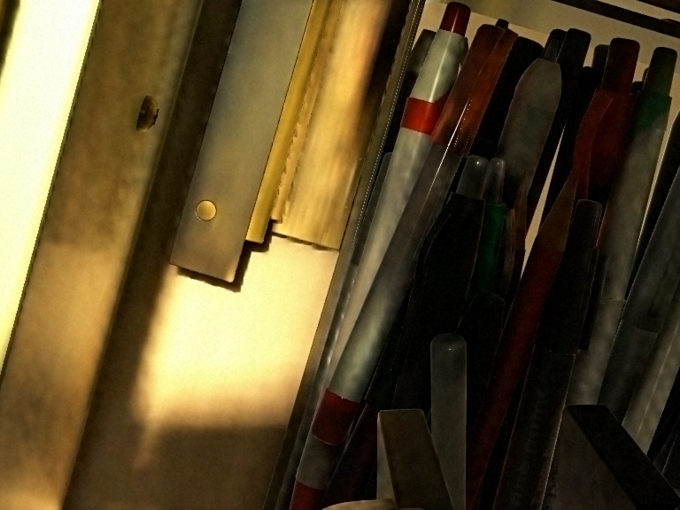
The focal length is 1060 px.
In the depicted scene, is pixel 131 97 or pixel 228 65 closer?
pixel 131 97

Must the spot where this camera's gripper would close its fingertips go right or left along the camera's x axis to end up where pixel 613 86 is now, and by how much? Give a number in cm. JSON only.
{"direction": "right", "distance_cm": 4.5}

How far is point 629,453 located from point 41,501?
163mm

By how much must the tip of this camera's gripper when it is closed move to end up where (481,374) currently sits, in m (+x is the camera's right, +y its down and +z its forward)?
(0.011, -0.004, 0.092)

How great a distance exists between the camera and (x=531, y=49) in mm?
286

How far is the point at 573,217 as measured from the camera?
0.854 feet

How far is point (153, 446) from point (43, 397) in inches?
3.76

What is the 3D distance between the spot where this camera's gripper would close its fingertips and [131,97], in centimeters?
10.7

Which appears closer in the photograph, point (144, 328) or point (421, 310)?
point (421, 310)

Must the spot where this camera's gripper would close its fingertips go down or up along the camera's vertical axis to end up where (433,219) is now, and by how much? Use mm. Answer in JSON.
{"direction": "up", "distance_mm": 42}

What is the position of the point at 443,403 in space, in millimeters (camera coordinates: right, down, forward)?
(25, 35, 253)

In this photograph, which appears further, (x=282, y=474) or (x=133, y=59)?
(x=282, y=474)

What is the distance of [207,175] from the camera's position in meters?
0.28

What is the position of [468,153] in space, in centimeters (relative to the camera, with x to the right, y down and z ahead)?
(3.3, -2.6, 27.1)

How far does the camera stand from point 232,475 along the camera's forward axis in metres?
0.31

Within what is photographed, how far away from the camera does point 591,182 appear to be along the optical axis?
270 mm

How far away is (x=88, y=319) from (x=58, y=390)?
21mm

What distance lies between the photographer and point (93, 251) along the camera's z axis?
22.9 cm

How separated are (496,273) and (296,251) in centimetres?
6.2

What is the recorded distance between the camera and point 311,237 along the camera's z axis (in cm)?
29.7

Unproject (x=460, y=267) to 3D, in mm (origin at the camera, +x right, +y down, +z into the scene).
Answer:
(29, 3, 255)

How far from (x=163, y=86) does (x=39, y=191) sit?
109mm

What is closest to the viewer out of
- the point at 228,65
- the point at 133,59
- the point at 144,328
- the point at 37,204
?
the point at 37,204

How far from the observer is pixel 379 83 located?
29.4 cm

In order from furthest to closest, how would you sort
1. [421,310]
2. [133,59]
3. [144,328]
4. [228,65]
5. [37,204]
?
[144,328], [228,65], [421,310], [133,59], [37,204]

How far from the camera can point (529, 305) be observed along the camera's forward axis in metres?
0.26

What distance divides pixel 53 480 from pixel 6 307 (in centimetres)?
11.9
